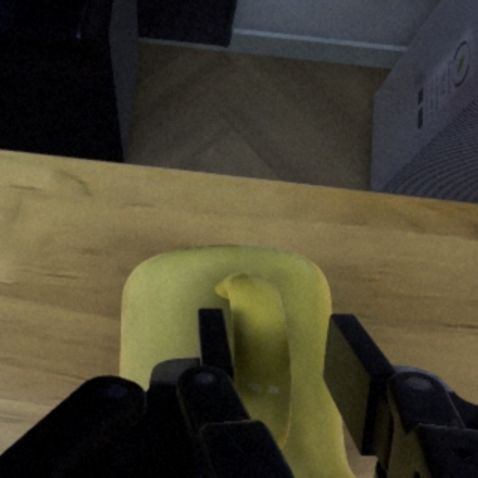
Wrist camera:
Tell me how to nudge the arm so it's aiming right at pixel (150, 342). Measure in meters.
0.038 meters to the left and 0.018 meters down

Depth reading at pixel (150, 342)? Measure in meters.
approx. 0.209 meters

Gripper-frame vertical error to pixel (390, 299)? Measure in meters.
0.036 meters down

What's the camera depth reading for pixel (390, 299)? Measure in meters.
approx. 0.295 meters

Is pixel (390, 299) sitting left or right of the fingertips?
right

